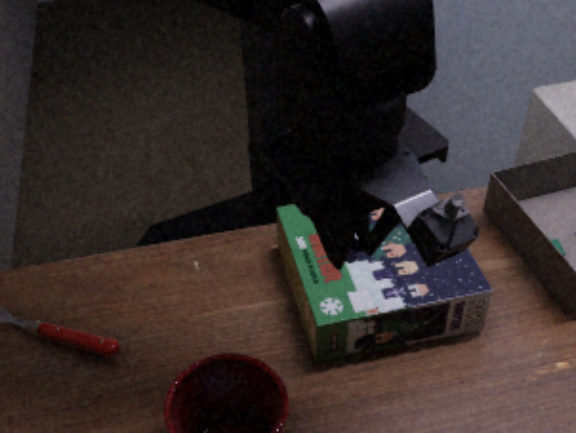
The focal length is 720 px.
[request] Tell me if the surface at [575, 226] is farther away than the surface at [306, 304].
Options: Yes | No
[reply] Yes
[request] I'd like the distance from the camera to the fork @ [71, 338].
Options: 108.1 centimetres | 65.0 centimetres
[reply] 65.0 centimetres
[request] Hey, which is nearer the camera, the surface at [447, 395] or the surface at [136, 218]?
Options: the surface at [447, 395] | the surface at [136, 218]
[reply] the surface at [447, 395]
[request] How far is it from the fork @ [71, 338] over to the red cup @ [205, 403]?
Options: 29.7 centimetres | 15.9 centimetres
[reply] 15.9 centimetres
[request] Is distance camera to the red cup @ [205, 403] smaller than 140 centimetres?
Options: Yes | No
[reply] Yes
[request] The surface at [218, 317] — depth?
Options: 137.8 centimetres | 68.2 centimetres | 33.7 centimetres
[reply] 68.2 centimetres
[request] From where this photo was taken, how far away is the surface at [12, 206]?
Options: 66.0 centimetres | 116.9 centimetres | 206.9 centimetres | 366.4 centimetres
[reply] 206.9 centimetres
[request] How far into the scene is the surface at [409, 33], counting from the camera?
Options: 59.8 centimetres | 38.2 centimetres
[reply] 38.2 centimetres
